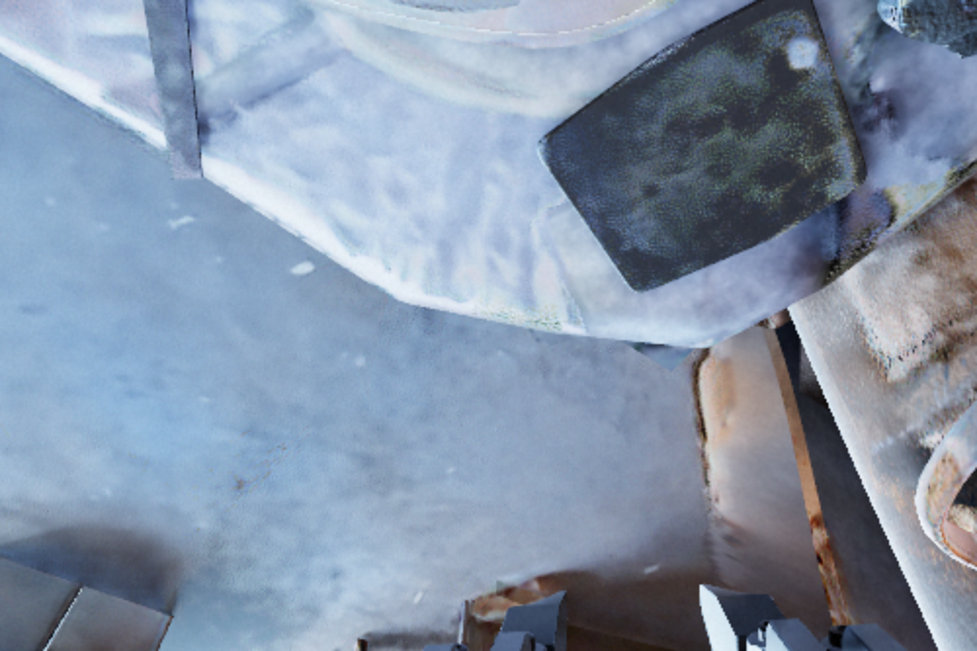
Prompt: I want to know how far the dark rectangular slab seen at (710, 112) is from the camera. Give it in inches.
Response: It's 16.2 in away.

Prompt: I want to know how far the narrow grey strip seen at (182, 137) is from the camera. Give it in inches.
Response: It's 16.5 in away.

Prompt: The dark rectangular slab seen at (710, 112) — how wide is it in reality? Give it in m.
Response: About 0.147 m, judging by the image.

